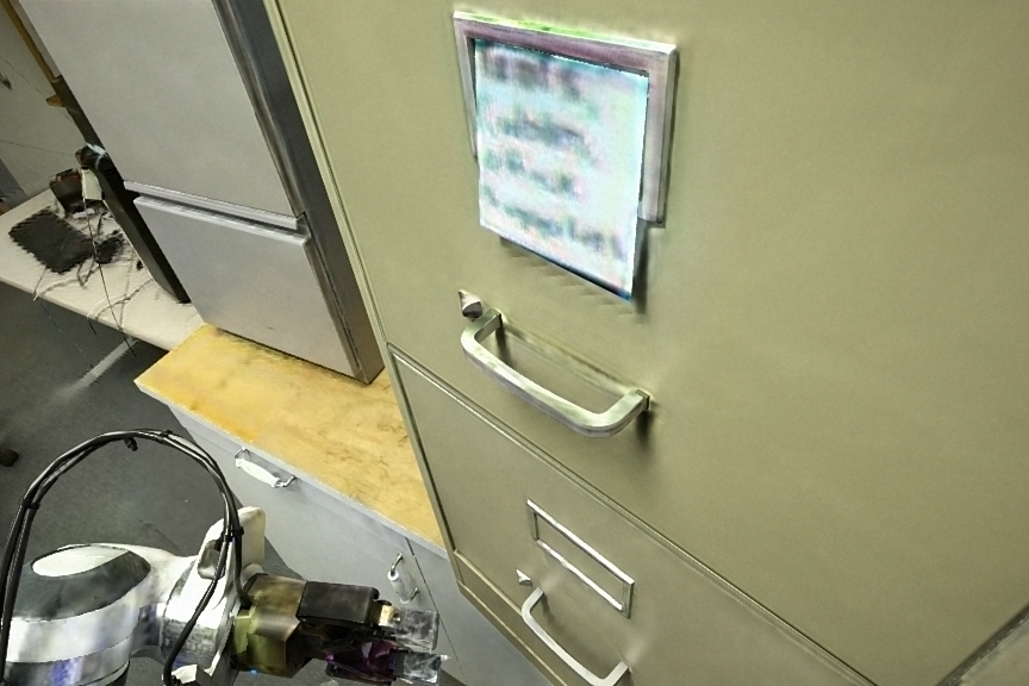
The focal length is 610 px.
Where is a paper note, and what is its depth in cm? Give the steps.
Location: (556, 198)
Edge pixels: (546, 259), (562, 57)
Span in pixels = √((562 − 546)² + (259 − 57)²) = 203 px
Real span ≈ 7.4 cm
Distance = focal length × real span / span in pixels = 610 × 7.4 / 203 = 22.2 cm
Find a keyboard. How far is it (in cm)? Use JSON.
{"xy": [61, 253], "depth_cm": 192.1}
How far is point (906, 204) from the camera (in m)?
0.141
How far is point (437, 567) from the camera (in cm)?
94.7
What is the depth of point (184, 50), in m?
0.695
